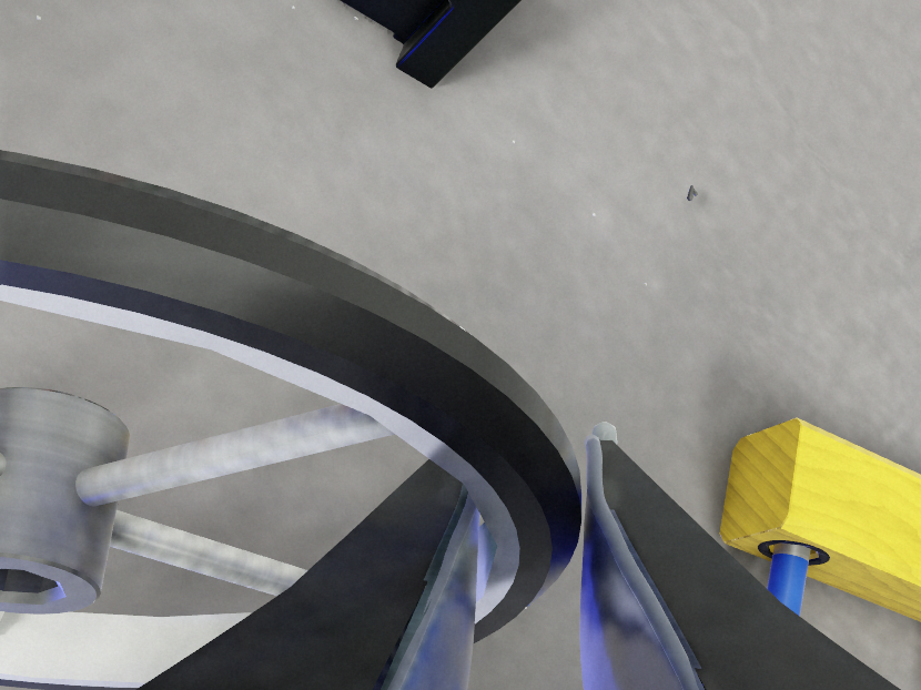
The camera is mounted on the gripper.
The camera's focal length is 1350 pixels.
Input: Tell me the horizontal and vertical moves to align the end effector with the yellow block near (872, 528). Use a full sentence.
Output: To center the yellow block near (872, 528) on the tool axis, the gripper moves 7.4 centimeters to the right and 9.5 centimeters down.
Input: How much does the wrist need to advance for the fingertips to be even with the yellow block near (872, 528)? Use a full sentence.
Output: The gripper's remaining advance to be level with the yellow block near (872, 528) is 13.1 centimeters.
